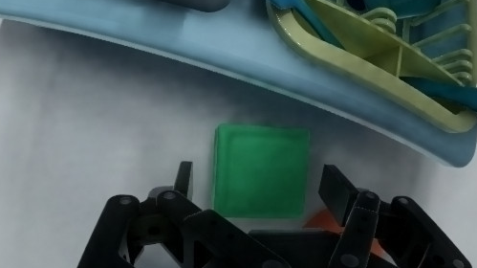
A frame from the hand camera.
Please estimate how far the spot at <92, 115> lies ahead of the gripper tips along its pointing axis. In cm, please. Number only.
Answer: 4.7
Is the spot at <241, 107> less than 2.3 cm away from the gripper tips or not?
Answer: nope
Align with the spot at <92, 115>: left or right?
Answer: left
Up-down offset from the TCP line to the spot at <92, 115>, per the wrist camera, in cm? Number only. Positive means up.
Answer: 2.4
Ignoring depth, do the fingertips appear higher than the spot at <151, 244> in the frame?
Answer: yep
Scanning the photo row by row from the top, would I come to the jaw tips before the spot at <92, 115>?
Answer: nope
